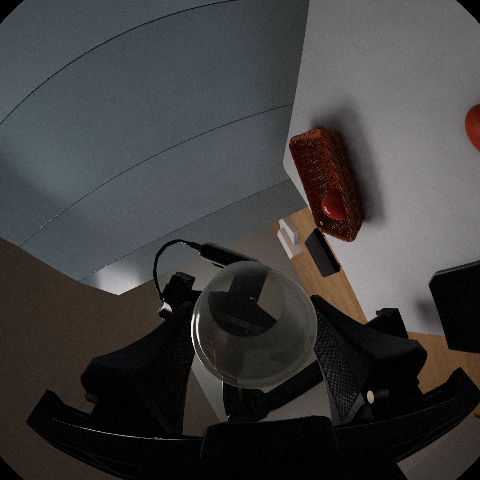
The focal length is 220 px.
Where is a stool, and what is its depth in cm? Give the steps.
Position in the image: (330, 265)
Edge pixels: (311, 233), (333, 274)
Span in pixels = √((333 - 311)² + (274 - 233)²) = 47 px
Actual span ≈ 36.6 cm
Distance = focal length · actual span / span in pixels = 220 · 36.6 / 47 = 171.3 cm
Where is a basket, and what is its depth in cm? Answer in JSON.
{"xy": [329, 164], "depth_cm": 53.5}
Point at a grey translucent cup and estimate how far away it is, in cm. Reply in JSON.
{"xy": [253, 321], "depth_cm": 8.7}
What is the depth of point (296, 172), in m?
0.77
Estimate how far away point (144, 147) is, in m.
0.60
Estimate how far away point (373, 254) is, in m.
0.52
